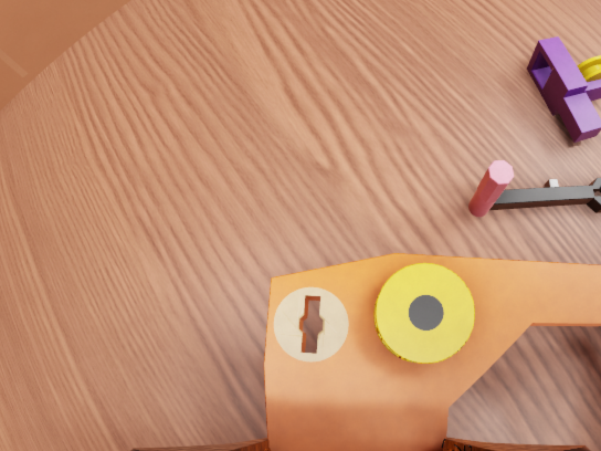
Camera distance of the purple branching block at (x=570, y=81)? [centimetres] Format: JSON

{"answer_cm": 21.6}

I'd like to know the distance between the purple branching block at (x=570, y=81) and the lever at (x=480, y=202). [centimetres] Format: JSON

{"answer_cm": 9.8}

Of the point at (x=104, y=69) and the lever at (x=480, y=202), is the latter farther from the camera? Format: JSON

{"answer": false}

